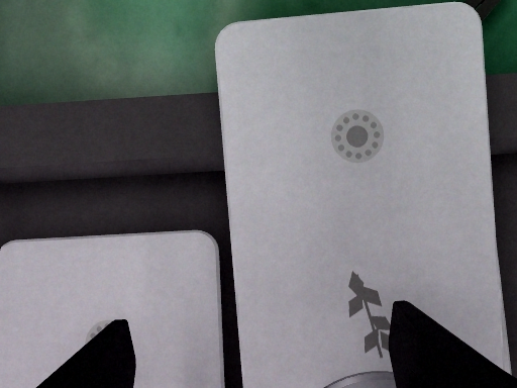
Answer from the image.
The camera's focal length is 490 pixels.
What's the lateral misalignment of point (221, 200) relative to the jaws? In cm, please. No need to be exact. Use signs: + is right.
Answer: -1
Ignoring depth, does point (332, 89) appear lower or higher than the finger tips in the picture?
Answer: Higher.
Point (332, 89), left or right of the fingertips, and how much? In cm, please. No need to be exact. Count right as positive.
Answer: 2
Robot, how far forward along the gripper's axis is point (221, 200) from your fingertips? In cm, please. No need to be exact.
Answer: 6
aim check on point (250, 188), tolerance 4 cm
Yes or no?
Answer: Yes.
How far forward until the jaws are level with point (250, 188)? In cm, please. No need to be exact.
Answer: 4
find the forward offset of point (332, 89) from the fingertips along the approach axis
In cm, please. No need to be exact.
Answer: 5
